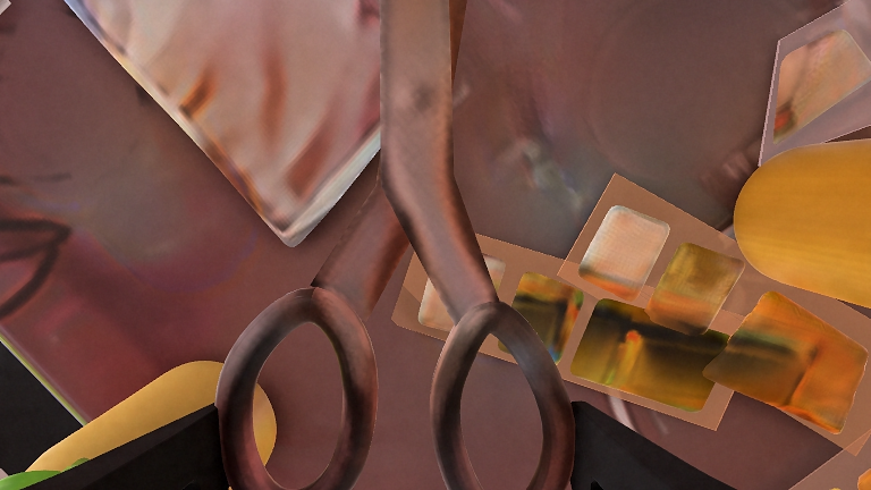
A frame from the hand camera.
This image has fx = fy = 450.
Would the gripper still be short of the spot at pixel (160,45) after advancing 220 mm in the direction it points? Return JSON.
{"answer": false}
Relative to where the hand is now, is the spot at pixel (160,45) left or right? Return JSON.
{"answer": "left"}
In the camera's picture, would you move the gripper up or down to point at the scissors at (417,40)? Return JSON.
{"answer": "up"}
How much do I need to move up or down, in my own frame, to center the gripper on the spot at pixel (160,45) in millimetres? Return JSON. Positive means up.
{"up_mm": 84}
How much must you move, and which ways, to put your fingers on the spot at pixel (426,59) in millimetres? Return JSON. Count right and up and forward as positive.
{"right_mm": 6, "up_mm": 71, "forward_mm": 6}
